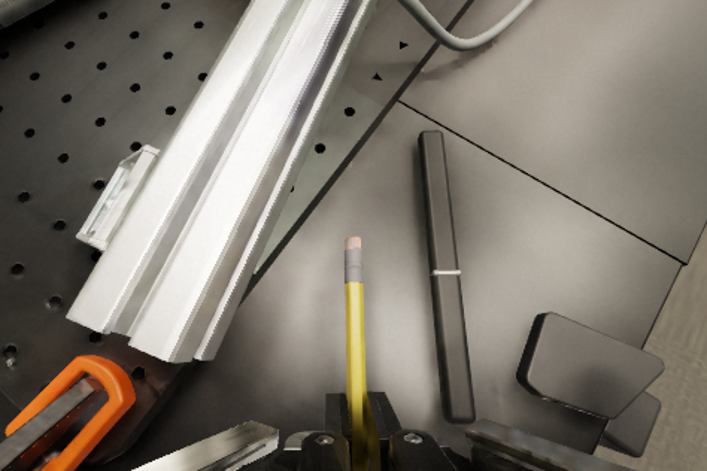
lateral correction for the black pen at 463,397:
right
